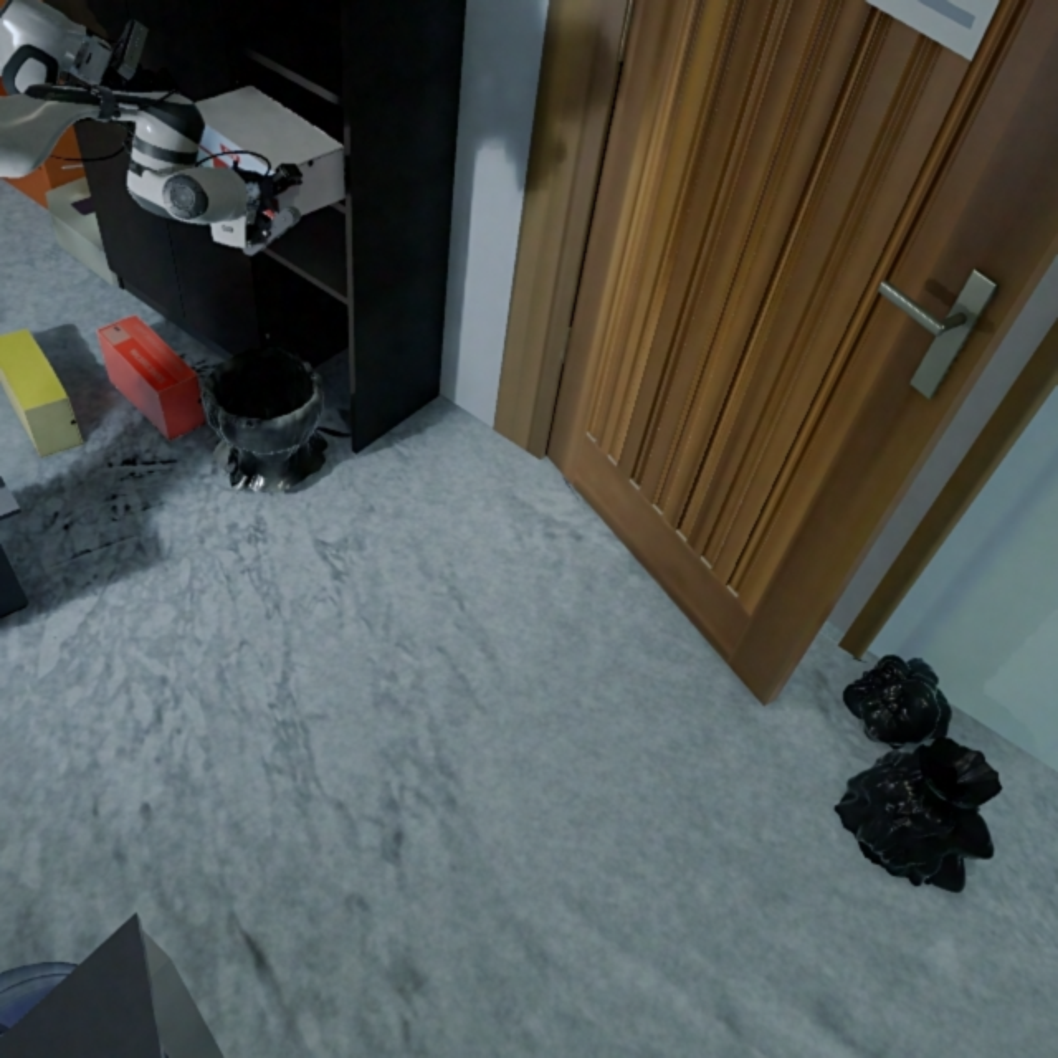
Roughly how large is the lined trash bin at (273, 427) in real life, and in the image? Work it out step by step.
Real size: about 35.2 cm
Opposite edges: (254, 349), (280, 492)
Size in pixels = sqrt((280 - 254)^2 + (492 - 349)^2) = 145 px
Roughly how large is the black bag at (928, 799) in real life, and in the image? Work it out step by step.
Real size: about 30.0 cm
Opposite edges: (893, 876), (955, 742)
Size in pixels = sqrt((955 - 893)^2 + (876 - 742)^2) = 148 px
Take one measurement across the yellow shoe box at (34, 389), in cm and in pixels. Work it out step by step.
Real size: about 32.3 cm
Opposite edges: (5, 335), (66, 449)
Size in pixels = sqrt((66 - 5)^2 + (449 - 335)^2) = 129 px
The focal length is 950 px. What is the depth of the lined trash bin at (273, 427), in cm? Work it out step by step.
Distance from the camera = focal length * real size / size in pixels = 950 * 35.2 / 145 = 230.6 cm
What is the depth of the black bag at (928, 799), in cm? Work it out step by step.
Distance from the camera = focal length * real size / size in pixels = 950 * 30.0 / 148 = 192.6 cm
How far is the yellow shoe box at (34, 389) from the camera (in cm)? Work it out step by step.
Distance from the camera = focal length * real size / size in pixels = 950 * 32.3 / 129 = 237.9 cm
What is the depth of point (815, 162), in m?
1.49
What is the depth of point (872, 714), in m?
2.08
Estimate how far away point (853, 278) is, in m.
1.50
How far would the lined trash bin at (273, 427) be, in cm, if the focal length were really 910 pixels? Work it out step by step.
Distance from the camera = focal length * real size / size in pixels = 910 * 35.2 / 145 = 220.9 cm
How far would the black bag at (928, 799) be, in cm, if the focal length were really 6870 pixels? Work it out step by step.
Distance from the camera = focal length * real size / size in pixels = 6870 * 30.0 / 148 = 1392.6 cm
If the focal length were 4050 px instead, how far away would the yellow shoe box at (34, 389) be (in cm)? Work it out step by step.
Distance from the camera = focal length * real size / size in pixels = 4050 * 32.3 / 129 = 1014.1 cm
